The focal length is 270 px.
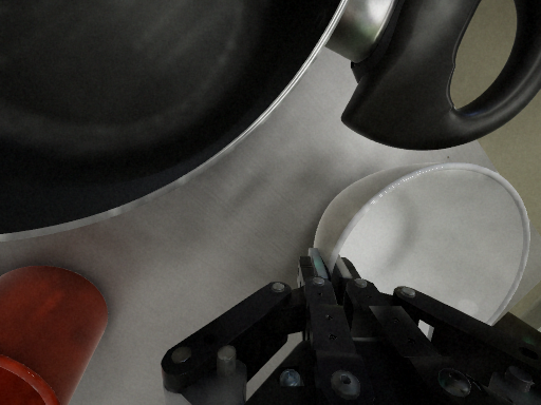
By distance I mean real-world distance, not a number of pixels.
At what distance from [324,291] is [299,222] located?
10.0 cm

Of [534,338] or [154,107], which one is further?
[534,338]

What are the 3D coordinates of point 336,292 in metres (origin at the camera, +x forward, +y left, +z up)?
(0.132, -0.032, -0.044)

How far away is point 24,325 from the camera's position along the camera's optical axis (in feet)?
0.443

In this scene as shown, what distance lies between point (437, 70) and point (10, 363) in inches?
7.87

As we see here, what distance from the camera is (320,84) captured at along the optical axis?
0.186 m

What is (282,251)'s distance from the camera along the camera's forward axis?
0.216m

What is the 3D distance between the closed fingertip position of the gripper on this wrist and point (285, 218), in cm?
5.2

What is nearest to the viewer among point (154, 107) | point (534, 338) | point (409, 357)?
point (409, 357)

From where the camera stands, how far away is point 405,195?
8.25 inches

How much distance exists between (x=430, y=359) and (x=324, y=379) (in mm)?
30

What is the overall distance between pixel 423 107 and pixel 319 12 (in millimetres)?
52

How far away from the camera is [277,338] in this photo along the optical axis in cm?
11.4

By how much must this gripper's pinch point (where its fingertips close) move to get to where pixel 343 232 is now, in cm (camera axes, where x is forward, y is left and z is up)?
(-3.3, -0.5, 2.2)

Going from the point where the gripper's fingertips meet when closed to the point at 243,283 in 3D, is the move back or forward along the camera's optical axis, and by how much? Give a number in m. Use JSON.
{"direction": "forward", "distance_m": 0.050}

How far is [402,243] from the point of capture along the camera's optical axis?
22.7 centimetres

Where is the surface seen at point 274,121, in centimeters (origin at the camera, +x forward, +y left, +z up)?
(18.7, -0.3, 5.6)

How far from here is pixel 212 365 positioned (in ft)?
0.264

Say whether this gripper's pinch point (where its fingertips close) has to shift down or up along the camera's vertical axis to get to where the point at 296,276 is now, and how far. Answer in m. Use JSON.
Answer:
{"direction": "down", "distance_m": 0.026}

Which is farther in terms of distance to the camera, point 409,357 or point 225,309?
point 225,309

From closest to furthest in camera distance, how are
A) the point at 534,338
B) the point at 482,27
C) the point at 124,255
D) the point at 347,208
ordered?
the point at 347,208, the point at 124,255, the point at 534,338, the point at 482,27

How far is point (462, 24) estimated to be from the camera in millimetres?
81

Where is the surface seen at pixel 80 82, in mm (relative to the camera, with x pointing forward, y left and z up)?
(157, 111, 70)

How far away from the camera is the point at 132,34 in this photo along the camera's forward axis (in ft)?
0.509

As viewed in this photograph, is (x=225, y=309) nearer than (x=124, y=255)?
No

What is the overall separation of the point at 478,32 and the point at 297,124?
1.452 meters

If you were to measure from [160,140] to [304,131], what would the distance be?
3.84 inches
